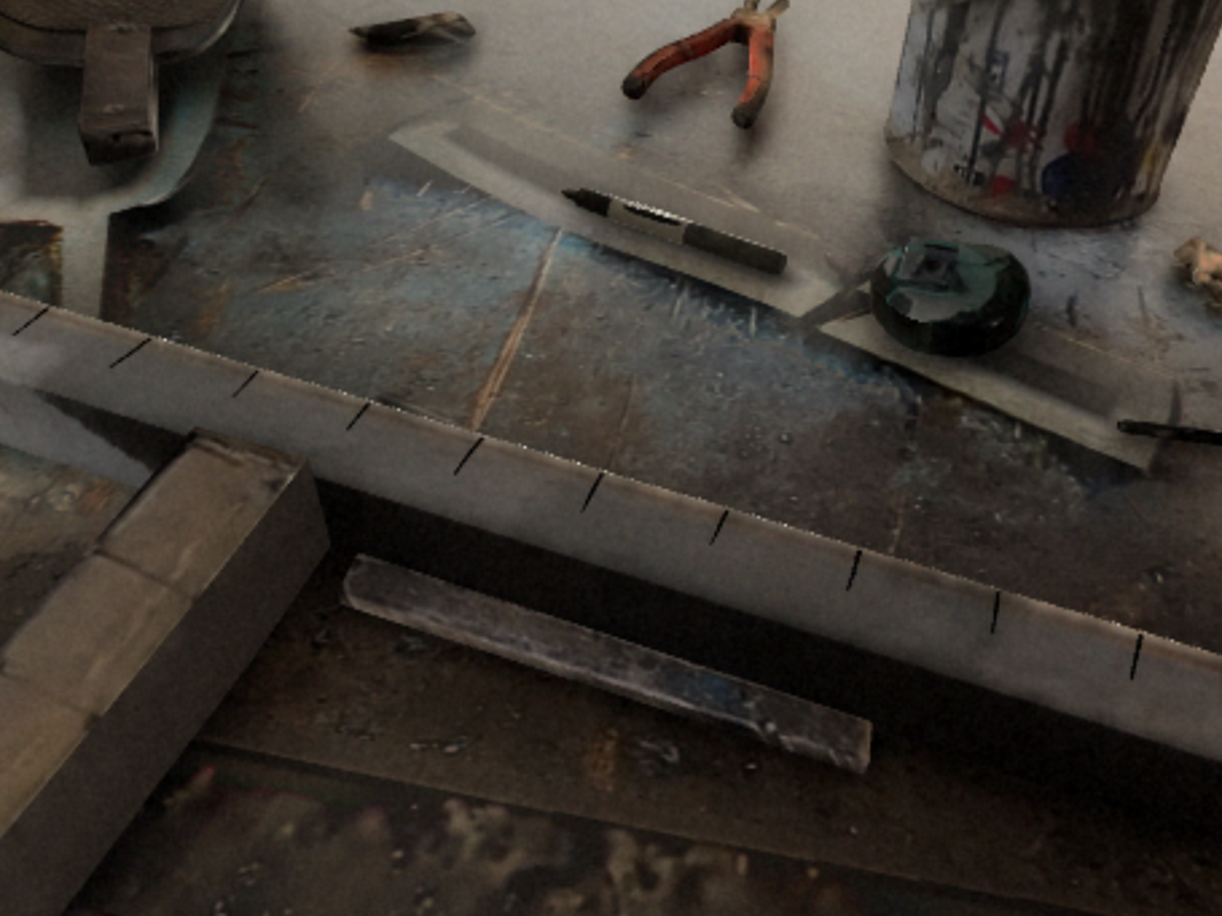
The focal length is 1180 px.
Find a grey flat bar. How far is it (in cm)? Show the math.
Location: (637, 678)
Edge pixels: (346, 577), (869, 749)
Apparent size = √((869 - 346)² + (749 - 577)²) = 551 px
Physical size ≈ 21.4 cm
Depth = focal length · physical size / apparent size = 1180 · 21.4 / 551 = 45.8 cm
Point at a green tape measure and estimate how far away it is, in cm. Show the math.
Location: (927, 291)
Edge pixels: (870, 290), (1028, 307)
Apparent size = √((1028 - 870)² + (307 - 290)²) = 159 px
Physical size ≈ 8.1 cm
Depth = focal length · physical size / apparent size = 1180 · 8.1 / 159 = 60.1 cm
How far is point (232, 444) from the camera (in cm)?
44.3
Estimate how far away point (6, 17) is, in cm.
75.8
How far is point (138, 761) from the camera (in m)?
0.397
